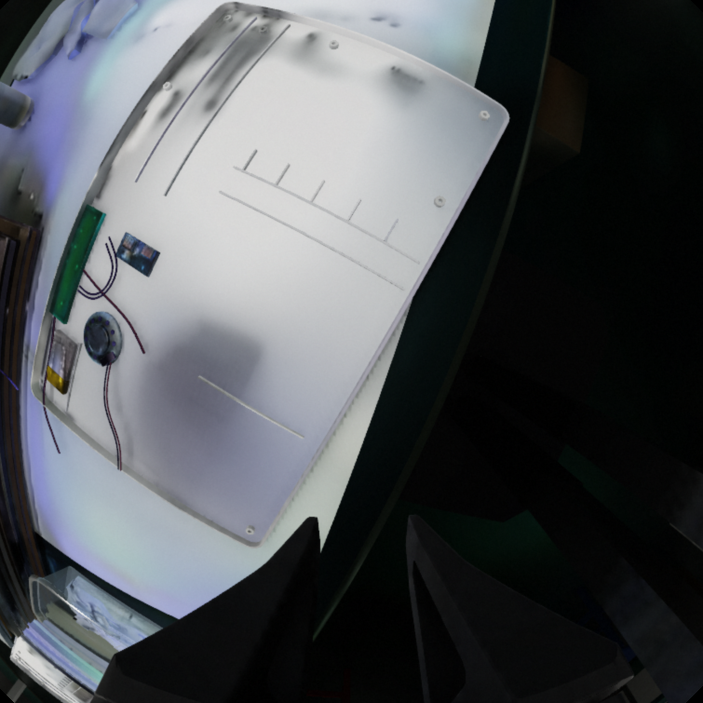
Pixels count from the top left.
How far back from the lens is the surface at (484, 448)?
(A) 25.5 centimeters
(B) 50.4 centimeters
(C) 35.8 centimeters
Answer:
(B)
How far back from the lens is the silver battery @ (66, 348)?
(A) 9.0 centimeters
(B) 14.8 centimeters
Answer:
(B)
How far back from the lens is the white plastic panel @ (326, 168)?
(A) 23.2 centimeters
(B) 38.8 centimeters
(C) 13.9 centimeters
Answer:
(C)
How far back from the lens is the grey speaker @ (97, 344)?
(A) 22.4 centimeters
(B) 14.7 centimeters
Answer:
(B)
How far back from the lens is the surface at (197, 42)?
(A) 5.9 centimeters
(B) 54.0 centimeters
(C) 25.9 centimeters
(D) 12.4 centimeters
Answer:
(D)
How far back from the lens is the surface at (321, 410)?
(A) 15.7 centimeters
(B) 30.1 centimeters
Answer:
(A)
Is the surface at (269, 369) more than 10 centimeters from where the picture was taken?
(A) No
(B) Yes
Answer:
(B)
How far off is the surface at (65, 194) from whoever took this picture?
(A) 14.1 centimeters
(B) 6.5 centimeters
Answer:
(A)
